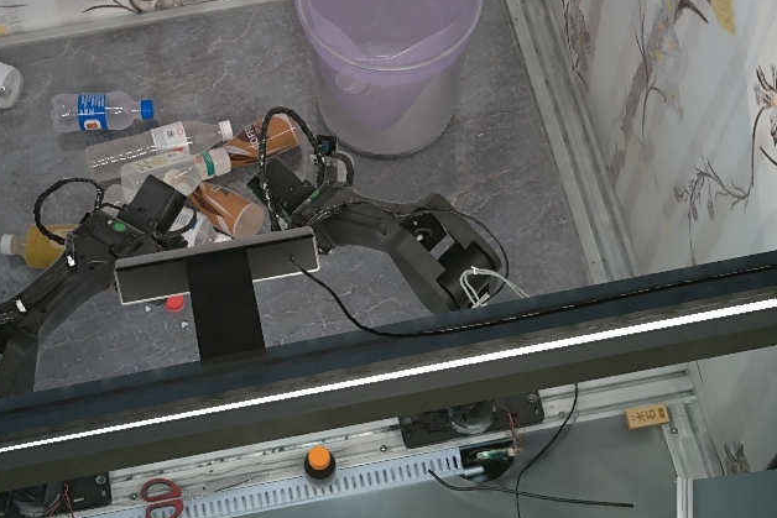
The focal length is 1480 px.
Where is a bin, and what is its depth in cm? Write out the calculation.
Location: (366, 118)
Edges: (318, 95), (455, 99)
Apparent size = √((455 - 318)² + (99 - 95)²) = 137 px
Actual size ≈ 20.5 cm
Distance from the camera = focal length · actual size / apparent size = 1480 · 20.5 / 137 = 221.5 cm
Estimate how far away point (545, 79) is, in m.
2.373
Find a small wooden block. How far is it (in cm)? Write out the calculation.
Location: (635, 420)
Edges: (627, 420), (667, 413)
Apparent size = √((667 - 627)² + (420 - 413)²) = 41 px
Actual size ≈ 5.8 cm
Distance from the camera = focal length · actual size / apparent size = 1480 · 5.8 / 41 = 209.4 cm
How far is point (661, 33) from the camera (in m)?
1.950
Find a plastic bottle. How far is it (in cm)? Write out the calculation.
Location: (63, 119)
Edges: (50, 112), (140, 110)
Apparent size = √((140 - 50)² + (112 - 110)²) = 90 px
Actual size ≈ 13.8 cm
Distance from the camera = focal length · actual size / apparent size = 1480 · 13.8 / 90 = 226.9 cm
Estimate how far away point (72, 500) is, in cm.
203.6
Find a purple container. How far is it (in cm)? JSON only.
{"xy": [427, 4], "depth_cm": 221.7}
